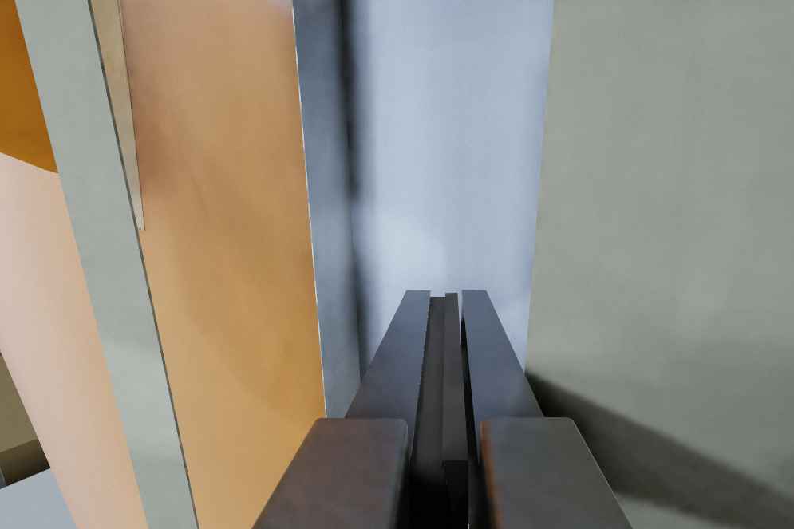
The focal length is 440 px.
### For the next grasp on the spot at <245, 71>, shift left or shift right?
left

### Tell me which way, left or right, the TCP should go for the spot at <325, 285>.
left

### need the TCP aimed at the spot at <216, 521>, camera frame up or down?
down

### What left-right shift would put the TCP in line with the spot at <216, 521>?
left: 0.139 meters

### would 0.04 meters of forward travel leave the gripper short of the spot at <245, 71>
yes

### How far is the spot at <325, 285> beyond where the jaws currently end, along the gripper axis?
0.038 meters

### How far forward is the spot at <216, 521>, measured from the fingertips along where the gripper points?
0.139 meters

